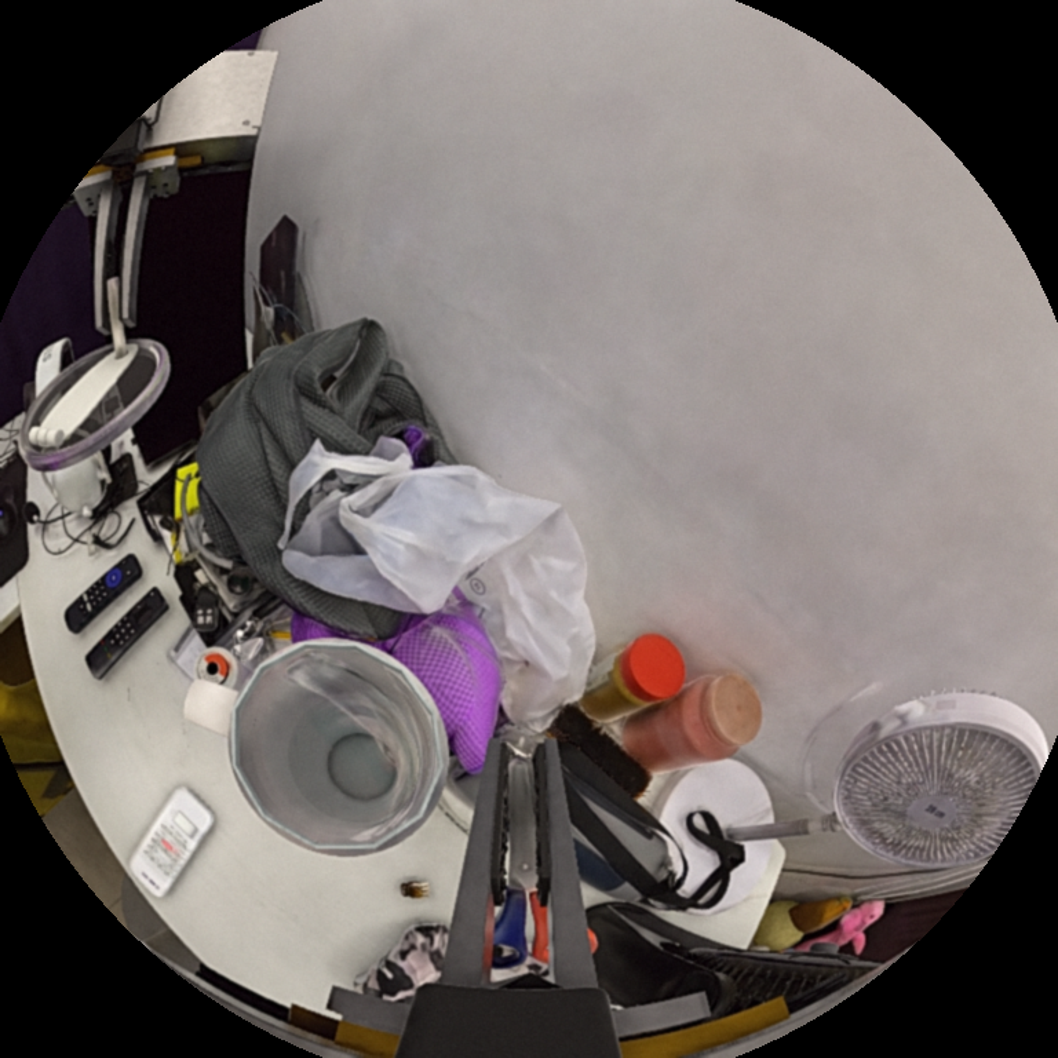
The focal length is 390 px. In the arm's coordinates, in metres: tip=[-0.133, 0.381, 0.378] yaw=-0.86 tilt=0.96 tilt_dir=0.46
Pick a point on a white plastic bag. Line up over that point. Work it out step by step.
White plastic bag: at (499, 546)
Spot straight below the gripper: (428, 778)
Error right in the image ≈ 0.011 m
Error up in the image ≈ 0.157 m
Image right, in the arm's axes = (cos(yaw), sin(yaw)) = (cos(-0.86), sin(-0.86)) = (0.652, -0.758)
Image up, in the arm's axes = (-sin(yaw), cos(yaw)) = (0.758, 0.652)
Move = error right * image right + error up * image up = 0.011 * (0.652, -0.758) + 0.157 * (0.758, 0.652) = (0.126, 0.094) m
New position = tip + move = (-0.133, 0.381) + (0.126, 0.094) = (-0.007, 0.475) m
Length of the move = sqrt(0.126^2 + 0.094^2) = 0.157 m
Already lined up (within 0.02 m)? 0.157 >= 0.02, so no
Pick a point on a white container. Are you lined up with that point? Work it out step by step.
White container: at (362, 779)
Spot straight below the gripper: (428, 778)
Error right in the image ≈ -0.067 m
Error up in the image ≈ -0.011 m
Image right, in the arm's axes = (cos(yaw), sin(yaw)) = (cos(-0.86), sin(-0.86)) = (0.652, -0.758)
Image up, in the arm's axes = (-sin(yaw), cos(yaw)) = (0.758, 0.652)
Move = error right * image right + error up * image up = -0.067 * (0.652, -0.758) + (-0.011) * (0.758, 0.652) = (-0.052, 0.044) m
New position = tip + move = (-0.133, 0.381) + (-0.052, 0.044) = (-0.185, 0.425) m
Length of the move = sqrt((-0.052)^2 + 0.044^2) = 0.068 m
Lined up (within 0.02 m)? 0.068 >= 0.02, so no
